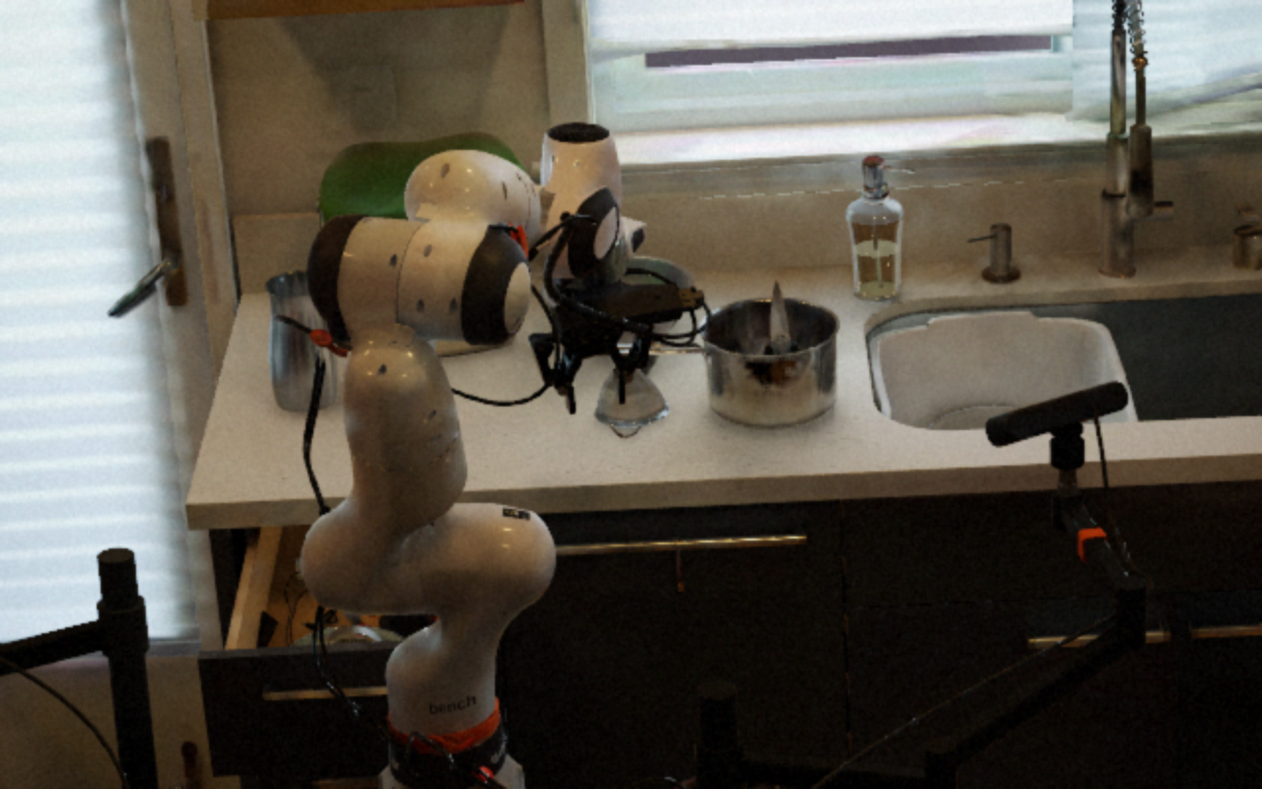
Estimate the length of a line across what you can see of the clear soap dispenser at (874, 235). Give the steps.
Physical size: about 18.6 cm
Endpoints: (867, 301), (883, 165)
Apparent size = sqrt((883 - 867)^2 + (301 - 165)^2) = 137 px
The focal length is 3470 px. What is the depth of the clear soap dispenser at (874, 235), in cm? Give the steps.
Depth = focal length * physical size / apparent size = 3470 * 18.6 / 137 = 471.1 cm
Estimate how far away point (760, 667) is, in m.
4.232
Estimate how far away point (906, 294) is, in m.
4.563
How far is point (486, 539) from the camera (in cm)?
344.1
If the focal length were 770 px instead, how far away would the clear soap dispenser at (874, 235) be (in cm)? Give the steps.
Depth = focal length * physical size / apparent size = 770 * 18.6 / 137 = 104.5 cm
